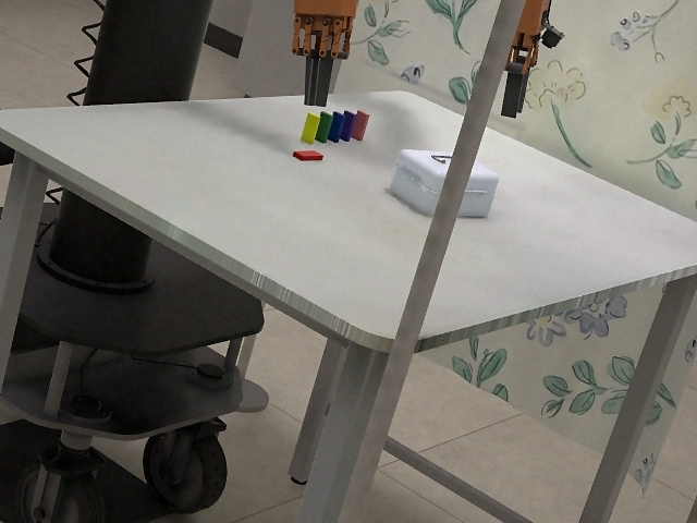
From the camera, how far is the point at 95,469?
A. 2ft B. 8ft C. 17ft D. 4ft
B.
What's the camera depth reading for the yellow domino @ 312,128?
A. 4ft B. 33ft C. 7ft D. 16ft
C.
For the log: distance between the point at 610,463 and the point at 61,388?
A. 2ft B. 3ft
B.
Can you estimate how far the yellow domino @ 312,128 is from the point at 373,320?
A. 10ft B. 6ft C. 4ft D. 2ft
D.
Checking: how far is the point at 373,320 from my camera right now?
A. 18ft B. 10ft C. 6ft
C.
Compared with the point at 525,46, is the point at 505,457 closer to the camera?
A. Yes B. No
B.
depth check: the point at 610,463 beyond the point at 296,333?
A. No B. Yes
A.
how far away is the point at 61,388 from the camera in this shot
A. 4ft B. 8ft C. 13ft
B.
